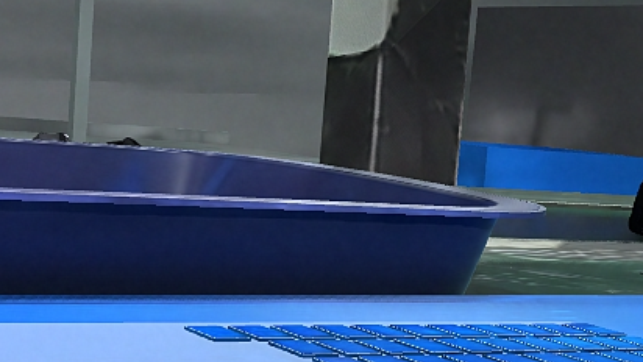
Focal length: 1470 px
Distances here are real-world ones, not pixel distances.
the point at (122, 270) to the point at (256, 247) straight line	1.3 in
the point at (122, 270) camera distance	13.1 in
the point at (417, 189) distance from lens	17.2 in
